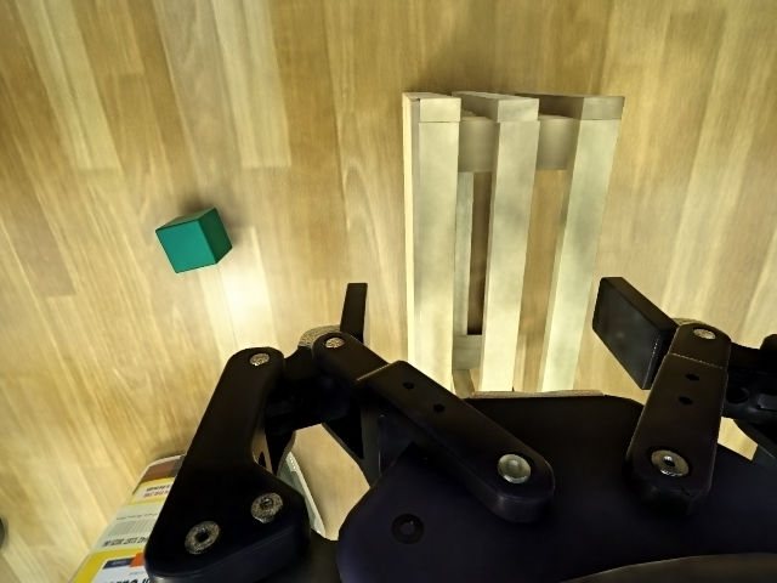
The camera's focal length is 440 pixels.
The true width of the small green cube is 33 mm.
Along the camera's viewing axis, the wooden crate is 155 mm out.
